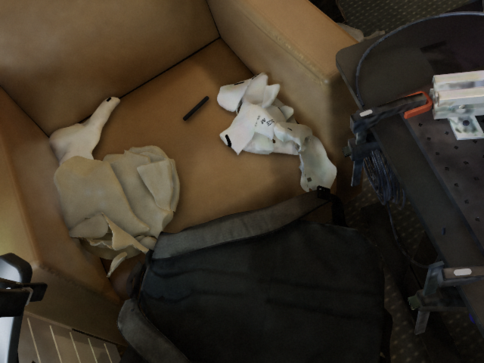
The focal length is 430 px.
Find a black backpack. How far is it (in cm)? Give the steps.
Location: (255, 272)
Edges: (130, 274), (384, 274)
Span in the image = 384 − 130 = 254 px
Physical span ≈ 49.3 cm
Depth = focal length × physical span / span in the image = 430 × 49.3 / 254 = 83.5 cm
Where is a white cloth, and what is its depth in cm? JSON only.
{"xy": [74, 144], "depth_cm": 107.4}
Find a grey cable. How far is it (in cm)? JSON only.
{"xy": [476, 13], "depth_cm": 60.8}
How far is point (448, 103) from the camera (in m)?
0.563
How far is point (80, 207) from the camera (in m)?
0.895
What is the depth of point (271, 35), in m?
0.860
